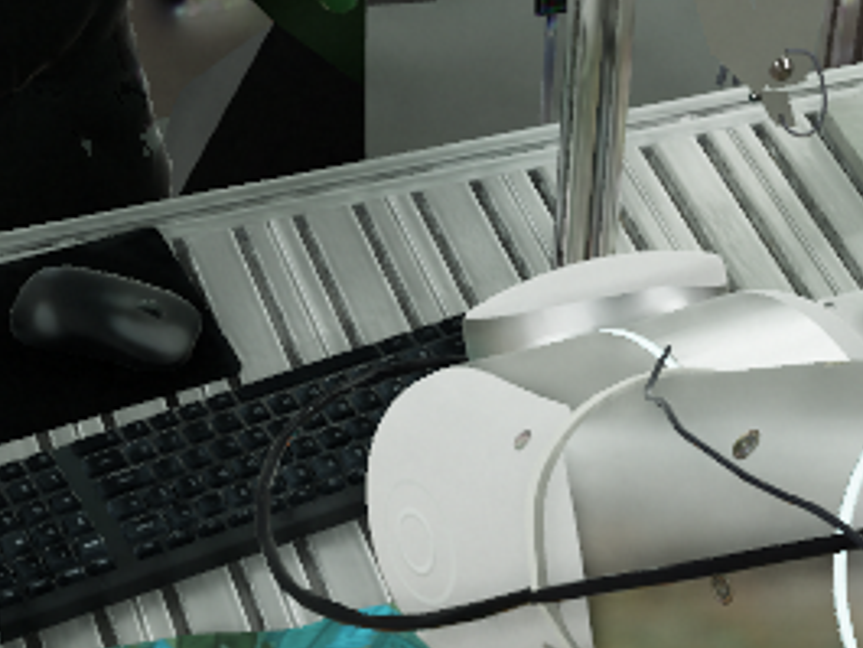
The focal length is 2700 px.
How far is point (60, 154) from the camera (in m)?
2.015
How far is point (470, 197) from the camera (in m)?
1.754
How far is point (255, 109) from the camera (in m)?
2.766
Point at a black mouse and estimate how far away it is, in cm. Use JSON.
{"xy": [118, 304], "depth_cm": 162.1}
